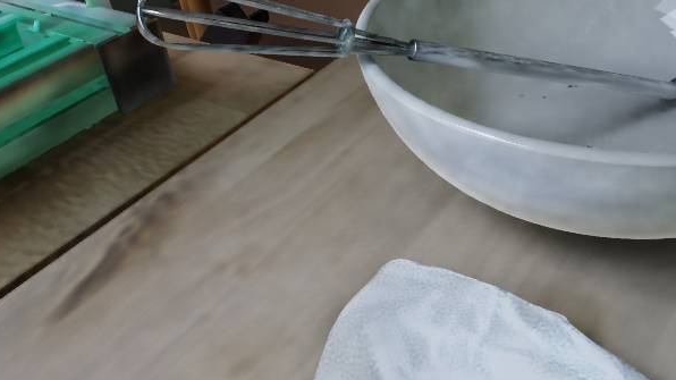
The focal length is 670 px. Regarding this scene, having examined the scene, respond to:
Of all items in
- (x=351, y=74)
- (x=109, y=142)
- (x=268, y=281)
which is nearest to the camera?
(x=268, y=281)

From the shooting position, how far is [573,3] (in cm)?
24.2

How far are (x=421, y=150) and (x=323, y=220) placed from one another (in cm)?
5.1

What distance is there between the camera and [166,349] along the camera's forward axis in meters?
0.171

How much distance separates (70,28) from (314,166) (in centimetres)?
21.2

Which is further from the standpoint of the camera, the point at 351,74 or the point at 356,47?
the point at 351,74

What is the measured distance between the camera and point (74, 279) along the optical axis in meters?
0.197

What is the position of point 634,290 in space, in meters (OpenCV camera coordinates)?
(0.075, 0.025, 0.170)

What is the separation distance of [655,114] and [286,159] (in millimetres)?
121

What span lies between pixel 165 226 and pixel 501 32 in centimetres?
13.6

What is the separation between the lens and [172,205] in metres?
0.221

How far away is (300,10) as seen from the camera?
16.6 centimetres

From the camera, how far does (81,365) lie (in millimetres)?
170

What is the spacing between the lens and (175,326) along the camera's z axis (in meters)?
0.178

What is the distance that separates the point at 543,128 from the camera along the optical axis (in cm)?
21.5

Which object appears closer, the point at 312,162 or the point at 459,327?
the point at 459,327

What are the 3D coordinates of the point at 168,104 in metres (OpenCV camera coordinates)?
(-0.098, -0.049, 0.386)
